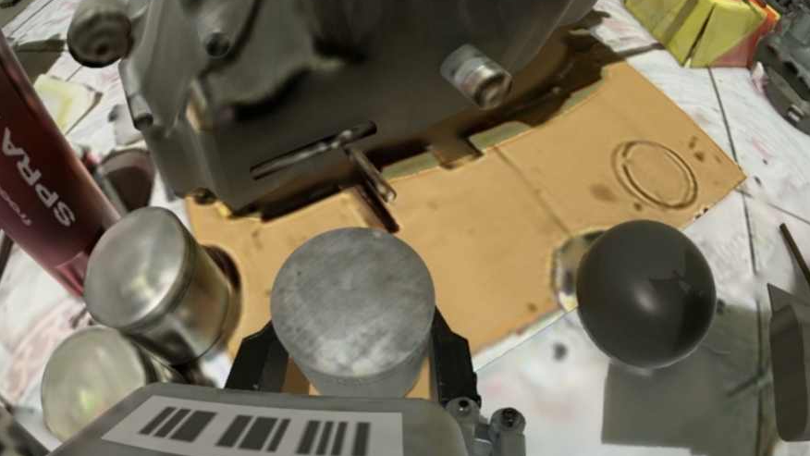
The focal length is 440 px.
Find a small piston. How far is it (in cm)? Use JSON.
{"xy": [167, 265], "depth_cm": 16.4}
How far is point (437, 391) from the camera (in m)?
0.125
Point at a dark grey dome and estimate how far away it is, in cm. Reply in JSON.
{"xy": [647, 279], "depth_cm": 17.7}
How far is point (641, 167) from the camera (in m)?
0.259
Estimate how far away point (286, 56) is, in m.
0.146
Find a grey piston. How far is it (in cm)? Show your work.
Pixel: (374, 282)
Edge pixels: (270, 309), (433, 313)
Size in pixels = sqrt((433 - 270)^2 + (313 - 309)^2) = 163 px
Real size ≈ 5.2 cm
Depth = focal length * real size / size in pixels = 440 * 5.2 / 163 = 14.0 cm
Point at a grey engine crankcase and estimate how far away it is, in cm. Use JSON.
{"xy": [272, 79], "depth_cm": 15.4}
